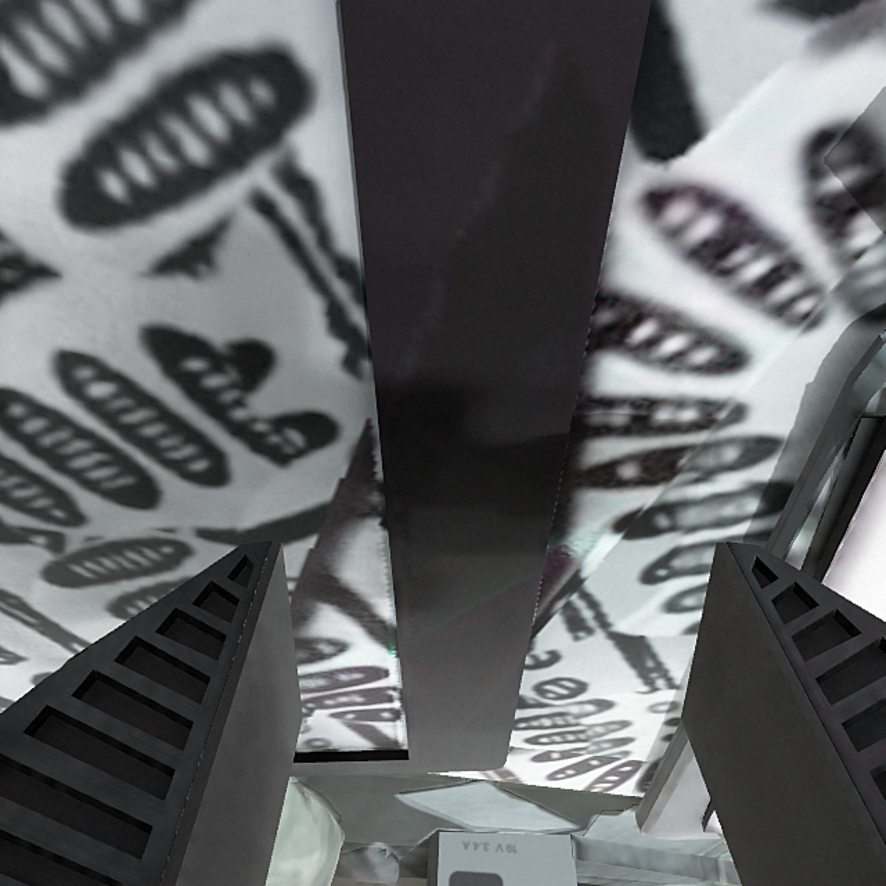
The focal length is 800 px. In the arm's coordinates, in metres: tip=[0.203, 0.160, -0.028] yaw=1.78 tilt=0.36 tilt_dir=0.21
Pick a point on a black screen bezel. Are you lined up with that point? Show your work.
Black screen bezel: pixel (510, 175)
Spot straight below the gripper: (485, 433)
Error right in the picture ≈ 0.001 m
Error up in the picture ≈ 0.041 m
Picture right, in the arm's axes = (cos(yaw), sin(yaw)) = (cos(1.78), sin(1.78)) = (-0.208, 0.978)
Picture up, in the arm's axes = (-sin(yaw), cos(yaw)) = (-0.978, -0.208)
Move = error right · picture right + error up · picture up = 0.001 · (-0.208, 0.978) + 0.041 · (-0.978, -0.208) = (-0.040, -0.008) m
Goal = tip + move = (0.203, 0.160) + (-0.040, -0.008) = (0.163, 0.152) m
Distance to move = √((-0.040)² + (-0.008)²) = 0.041 m
Lined up (within 0.02 m)? 0.041 ≥ 0.02, so no
